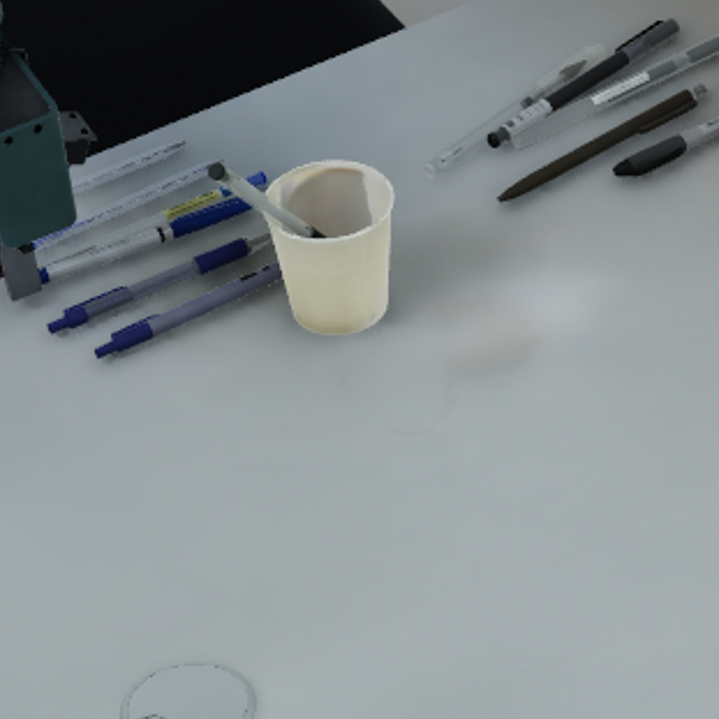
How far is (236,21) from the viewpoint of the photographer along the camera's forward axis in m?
3.85

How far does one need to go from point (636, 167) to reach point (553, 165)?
4.5 centimetres

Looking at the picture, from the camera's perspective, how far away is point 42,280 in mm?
3200

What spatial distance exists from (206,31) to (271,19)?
0.04 meters

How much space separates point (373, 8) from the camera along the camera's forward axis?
3.89m

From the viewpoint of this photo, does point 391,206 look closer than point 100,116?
Yes

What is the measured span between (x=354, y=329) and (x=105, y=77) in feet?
2.31

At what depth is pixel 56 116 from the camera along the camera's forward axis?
3050 mm

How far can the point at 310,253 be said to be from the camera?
3.11 meters

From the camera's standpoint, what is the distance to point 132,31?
3851 millimetres

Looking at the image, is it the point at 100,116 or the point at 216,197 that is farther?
the point at 100,116

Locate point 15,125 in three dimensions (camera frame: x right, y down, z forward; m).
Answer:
(-0.176, -0.119, 3.044)

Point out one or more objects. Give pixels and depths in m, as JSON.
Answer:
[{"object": "oval disc", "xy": [206, 715], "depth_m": 2.919}, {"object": "translucent pen", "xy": [597, 102], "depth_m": 3.276}]

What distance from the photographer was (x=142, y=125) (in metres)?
3.77

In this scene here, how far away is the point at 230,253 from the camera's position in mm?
3198

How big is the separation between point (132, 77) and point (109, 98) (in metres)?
0.03

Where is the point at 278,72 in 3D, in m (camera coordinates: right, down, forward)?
(-0.052, -0.183, 3.801)
